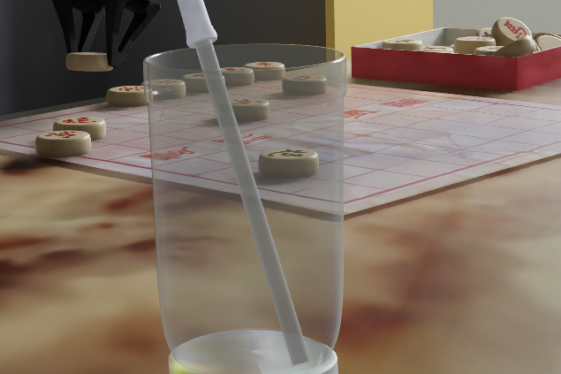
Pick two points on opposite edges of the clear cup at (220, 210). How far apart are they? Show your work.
Real size ≈ 7.7 cm
Opposite edges: (153, 210), (343, 210)
Size in pixels = 343 − 153 = 190 px
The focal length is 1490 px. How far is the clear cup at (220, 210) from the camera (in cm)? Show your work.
Depth = focal length × real size ÷ size in pixels = 1490 × 7.7 ÷ 190 = 60.4 cm
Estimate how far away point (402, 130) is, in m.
1.30
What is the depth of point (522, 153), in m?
1.19
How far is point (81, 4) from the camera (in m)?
1.47
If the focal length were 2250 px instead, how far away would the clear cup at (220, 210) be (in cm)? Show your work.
Depth = focal length × real size ÷ size in pixels = 2250 × 7.7 ÷ 190 = 91.2 cm
